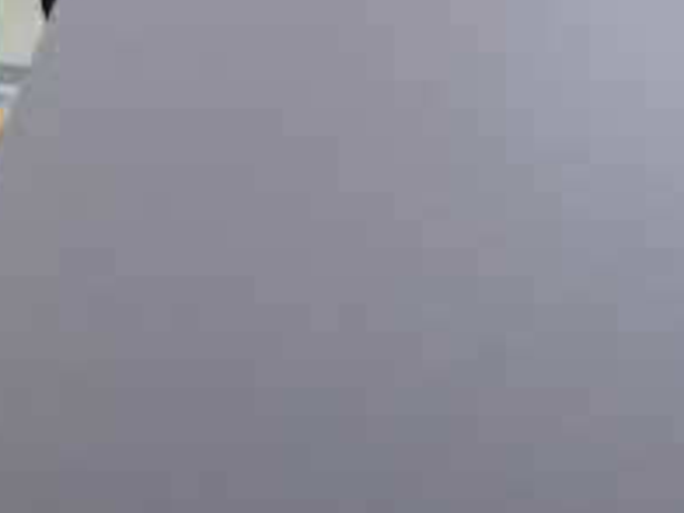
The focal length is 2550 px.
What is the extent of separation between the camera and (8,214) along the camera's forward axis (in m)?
1.161

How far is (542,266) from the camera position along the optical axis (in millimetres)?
1110

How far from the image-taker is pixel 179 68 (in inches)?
47.78

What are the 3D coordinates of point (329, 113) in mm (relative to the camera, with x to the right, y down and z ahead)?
(-6, -66, 1184)

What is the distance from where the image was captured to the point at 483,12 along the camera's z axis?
4.000ft

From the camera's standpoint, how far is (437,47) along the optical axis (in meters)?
1.206

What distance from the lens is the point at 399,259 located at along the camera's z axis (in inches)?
44.12

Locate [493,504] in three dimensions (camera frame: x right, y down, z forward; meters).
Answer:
(0.061, 0.100, 1.029)

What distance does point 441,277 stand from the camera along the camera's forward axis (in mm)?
1112

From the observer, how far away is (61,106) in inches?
47.40

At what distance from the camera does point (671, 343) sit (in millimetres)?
1075

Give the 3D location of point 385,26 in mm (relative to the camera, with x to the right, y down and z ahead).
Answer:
(21, -109, 1219)
